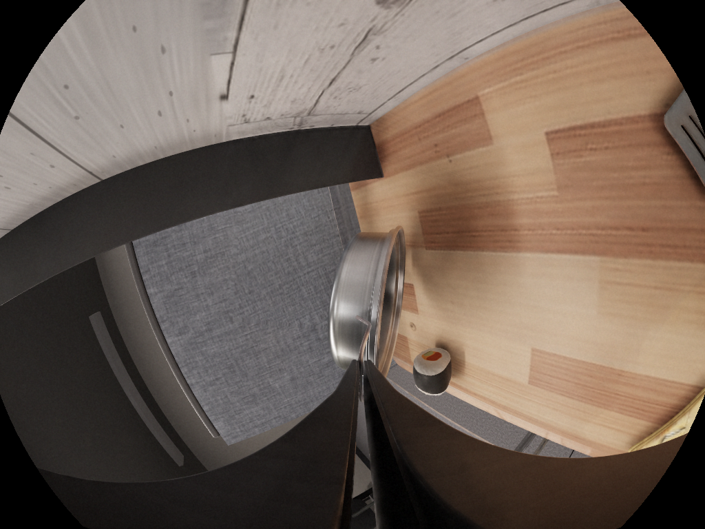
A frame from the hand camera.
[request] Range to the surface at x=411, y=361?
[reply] Somewhere near 25.5 cm.
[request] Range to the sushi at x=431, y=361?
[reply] Somewhere near 18.8 cm.
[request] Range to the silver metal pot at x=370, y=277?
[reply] Somewhere near 12.1 cm.
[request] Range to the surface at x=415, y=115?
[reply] Somewhere near 15.2 cm.
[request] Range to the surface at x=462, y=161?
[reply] Somewhere near 13.6 cm.
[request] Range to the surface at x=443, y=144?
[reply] Somewhere near 14.2 cm.
